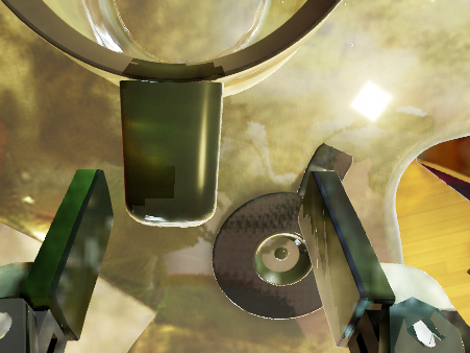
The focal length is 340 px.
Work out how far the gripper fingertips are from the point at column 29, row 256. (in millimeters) 250 mm
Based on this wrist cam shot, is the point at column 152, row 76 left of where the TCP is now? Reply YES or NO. YES
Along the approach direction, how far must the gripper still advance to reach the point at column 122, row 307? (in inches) 3.0 in
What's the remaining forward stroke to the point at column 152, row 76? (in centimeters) 2.1 cm
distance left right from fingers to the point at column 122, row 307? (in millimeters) 75 mm left
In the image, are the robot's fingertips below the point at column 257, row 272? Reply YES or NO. NO
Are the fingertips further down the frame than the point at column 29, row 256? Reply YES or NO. NO
